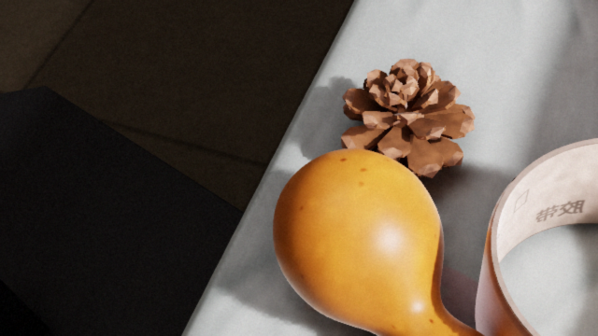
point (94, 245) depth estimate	85.1 cm
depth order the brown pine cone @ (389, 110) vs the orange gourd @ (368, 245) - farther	the brown pine cone
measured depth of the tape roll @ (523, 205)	23.4 cm
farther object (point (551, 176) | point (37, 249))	point (37, 249)
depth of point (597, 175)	23.4 cm
